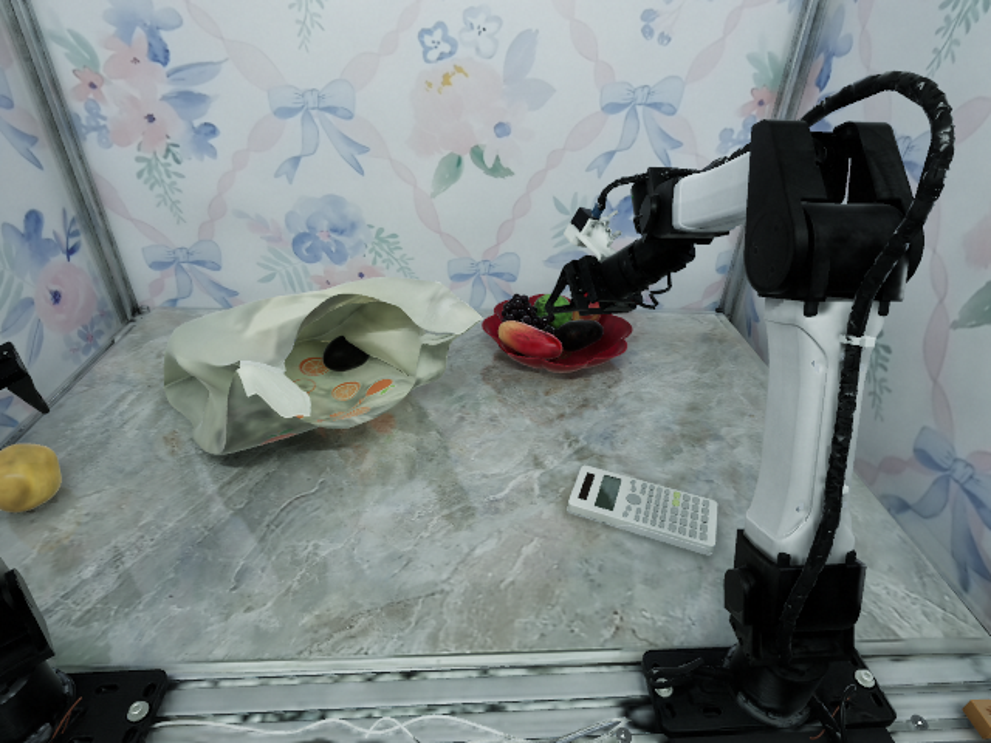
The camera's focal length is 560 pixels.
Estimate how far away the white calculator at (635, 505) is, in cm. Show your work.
True span ~ 16.5 cm
Edge pixels: (574, 486), (716, 530)
Span in the image = sqrt((716 - 574)**2 + (530 - 486)**2) = 149 px
Distance from the camera = focal length * true span / span in the image = 560 * 16.5 / 149 = 62.0 cm
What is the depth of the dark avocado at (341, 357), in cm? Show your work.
True span ~ 5.8 cm
Edge pixels: (326, 346), (357, 368)
Span in the image = sqrt((357 - 326)**2 + (368 - 346)**2) = 38 px
Distance from the camera = focal length * true span / span in the image = 560 * 5.8 / 38 = 85.5 cm
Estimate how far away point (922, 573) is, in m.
0.61
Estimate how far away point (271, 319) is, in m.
0.70
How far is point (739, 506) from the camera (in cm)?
67.9
